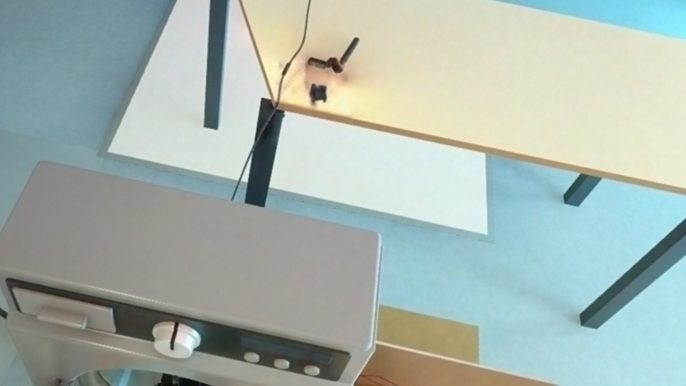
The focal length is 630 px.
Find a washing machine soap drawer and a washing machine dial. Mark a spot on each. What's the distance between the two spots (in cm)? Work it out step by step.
Washing machine soap drawer: at (90, 317), depth: about 64.9 cm
Washing machine dial: at (178, 338), depth: about 62.8 cm
Difference in the image plane: about 9.5 cm
Depth difference = 64.9 - 62.8 = 2.1 cm
Total distance = sqrt(difference in the image plane^2 + depth difference^2) = sqrt(9.5^2 + 2.1^2) = 9.7 cm
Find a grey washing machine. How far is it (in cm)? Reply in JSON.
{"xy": [302, 278], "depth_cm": 64.3}
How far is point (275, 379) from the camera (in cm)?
68.1
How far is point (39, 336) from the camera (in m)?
0.685
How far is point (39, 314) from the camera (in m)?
0.642
